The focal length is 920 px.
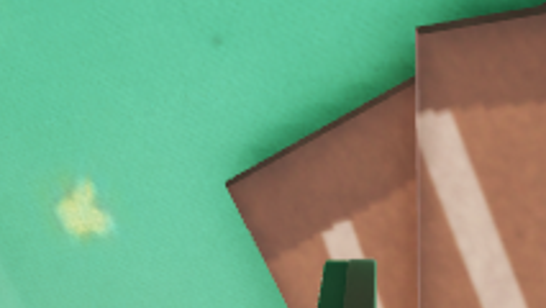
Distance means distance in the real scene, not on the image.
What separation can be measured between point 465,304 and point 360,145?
3.3 centimetres

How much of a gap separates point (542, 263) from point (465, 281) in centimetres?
1.4

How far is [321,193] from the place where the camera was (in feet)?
0.554

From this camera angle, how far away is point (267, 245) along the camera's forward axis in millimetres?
178

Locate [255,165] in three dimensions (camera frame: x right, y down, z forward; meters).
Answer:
(-0.003, 0.002, 0.176)

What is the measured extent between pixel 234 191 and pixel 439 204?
4.3 centimetres

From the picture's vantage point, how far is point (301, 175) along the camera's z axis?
0.170 meters

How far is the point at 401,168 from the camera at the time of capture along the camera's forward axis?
0.160 metres

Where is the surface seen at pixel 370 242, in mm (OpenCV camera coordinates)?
(17, 16, 167)

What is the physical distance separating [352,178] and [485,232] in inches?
1.05

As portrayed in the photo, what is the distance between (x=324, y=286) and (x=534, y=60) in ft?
0.216

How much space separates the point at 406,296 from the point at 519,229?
2.8cm

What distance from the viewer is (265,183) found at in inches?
6.85

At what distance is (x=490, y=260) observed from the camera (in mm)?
152

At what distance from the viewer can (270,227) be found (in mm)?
176

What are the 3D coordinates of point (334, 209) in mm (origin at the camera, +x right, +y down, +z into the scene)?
(11, 10, 168)

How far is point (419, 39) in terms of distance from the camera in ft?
0.482

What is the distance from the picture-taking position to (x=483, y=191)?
0.149 meters
